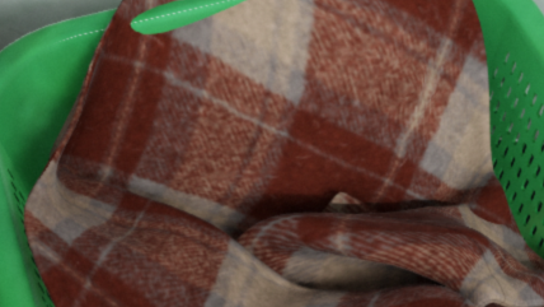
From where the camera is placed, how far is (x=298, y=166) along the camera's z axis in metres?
0.658

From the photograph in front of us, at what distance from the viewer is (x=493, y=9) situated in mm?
665

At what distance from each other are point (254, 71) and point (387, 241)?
0.125 meters

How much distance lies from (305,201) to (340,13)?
88 millimetres

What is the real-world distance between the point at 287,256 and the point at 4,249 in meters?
0.121

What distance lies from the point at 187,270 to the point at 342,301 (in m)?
0.069

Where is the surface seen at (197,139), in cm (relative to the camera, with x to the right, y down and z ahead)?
(-3.5, -0.7, 66.8)

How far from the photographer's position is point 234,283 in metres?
0.589

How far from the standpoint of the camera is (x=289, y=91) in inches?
26.03

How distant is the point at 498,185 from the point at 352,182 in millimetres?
67

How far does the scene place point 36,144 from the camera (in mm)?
654

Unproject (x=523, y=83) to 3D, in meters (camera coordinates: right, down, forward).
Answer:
(0.113, -0.031, 0.650)

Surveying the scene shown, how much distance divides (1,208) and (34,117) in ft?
0.272

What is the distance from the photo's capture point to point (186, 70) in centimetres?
66.1

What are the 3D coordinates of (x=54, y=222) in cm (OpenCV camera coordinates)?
(-8.8, 2.8, 57.6)

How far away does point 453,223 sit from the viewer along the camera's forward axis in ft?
1.940

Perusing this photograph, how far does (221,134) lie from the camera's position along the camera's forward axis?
669mm

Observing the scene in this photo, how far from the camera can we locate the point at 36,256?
0.552m
